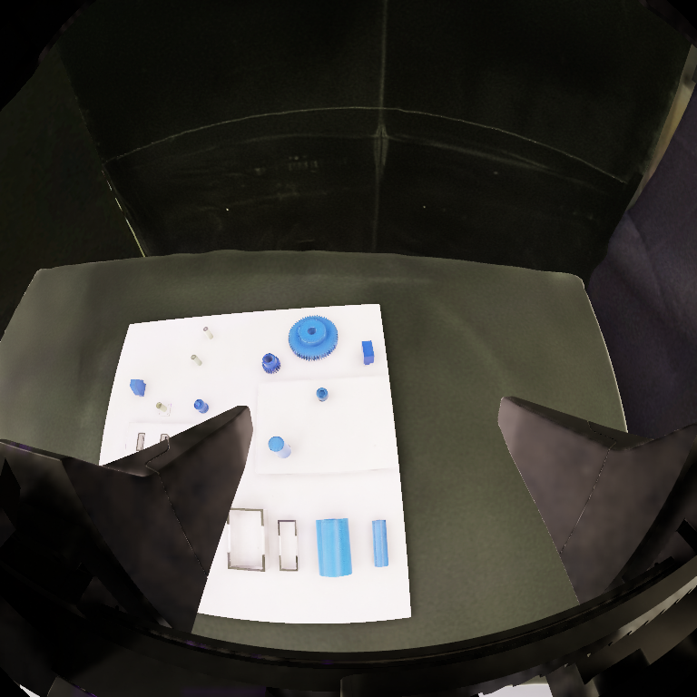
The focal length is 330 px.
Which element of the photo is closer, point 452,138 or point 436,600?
point 436,600

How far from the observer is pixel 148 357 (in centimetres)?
40.0

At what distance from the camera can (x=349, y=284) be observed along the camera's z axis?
0.466 m

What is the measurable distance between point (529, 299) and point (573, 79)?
0.632m

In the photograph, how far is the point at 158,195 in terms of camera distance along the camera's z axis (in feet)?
2.563

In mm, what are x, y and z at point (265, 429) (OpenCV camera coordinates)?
(-90, 89, 339)

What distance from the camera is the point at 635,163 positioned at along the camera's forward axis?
0.557 m

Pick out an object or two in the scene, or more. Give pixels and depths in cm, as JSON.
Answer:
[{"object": "thin blue rod", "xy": [380, 554], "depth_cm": 27.4}, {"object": "large blue cylinder", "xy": [329, 530], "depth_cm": 27.1}]

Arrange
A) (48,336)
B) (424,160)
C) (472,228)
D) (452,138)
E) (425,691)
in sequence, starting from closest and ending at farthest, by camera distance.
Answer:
(425,691) < (48,336) < (452,138) < (424,160) < (472,228)

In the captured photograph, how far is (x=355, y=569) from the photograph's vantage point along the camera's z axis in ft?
0.910

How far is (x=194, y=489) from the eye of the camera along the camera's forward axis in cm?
6.7

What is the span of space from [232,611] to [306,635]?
8.1cm

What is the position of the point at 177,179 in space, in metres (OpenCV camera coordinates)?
(-0.483, -0.477, 0.744)

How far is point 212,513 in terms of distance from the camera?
7.4 centimetres

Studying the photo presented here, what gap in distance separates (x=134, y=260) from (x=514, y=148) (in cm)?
93.1

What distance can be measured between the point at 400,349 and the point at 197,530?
36.2 centimetres

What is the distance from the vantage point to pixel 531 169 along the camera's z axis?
70.1cm

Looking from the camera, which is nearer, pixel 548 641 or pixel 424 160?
pixel 548 641
